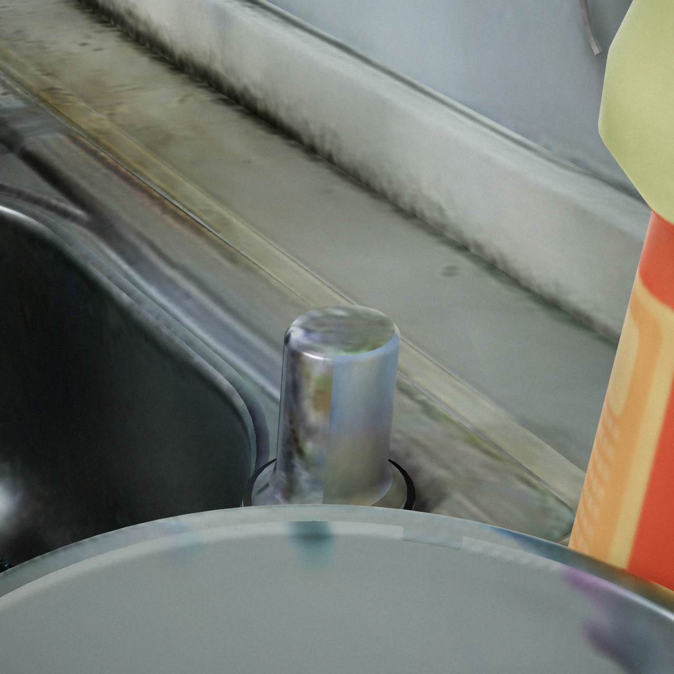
<question>What depth does the camera see the surface at (x=31, y=192) at?</question>
<answer>Maybe 0.569 m.</answer>
<question>In this picture, how far from the camera is the long hanging strip located at (x=583, y=11)?</question>
<answer>The long hanging strip located at (x=583, y=11) sits about 0.455 m away.</answer>
<question>How far is the surface at (x=12, y=377) from where the picture was taken?</question>
<answer>Around 0.601 m.</answer>
<question>what depth is the surface at (x=593, y=106) at</question>
<answer>That's 0.491 m.</answer>
<question>Which sits further from the lens, the surface at (x=222, y=308) or the surface at (x=430, y=655)?</question>
<answer>The surface at (x=222, y=308) is deeper.</answer>
<question>the camera and the surface at (x=175, y=234) more than 1.3 m apart? Answer yes or no.</question>
<answer>No</answer>
<question>What's the distance from my viewpoint to the surface at (x=378, y=37)?</question>
<answer>The surface at (x=378, y=37) sits about 0.582 m away.</answer>
<question>The surface at (x=430, y=655) is how far from the long hanging strip located at (x=583, y=11)?</question>
<answer>That's roughly 0.240 m.</answer>
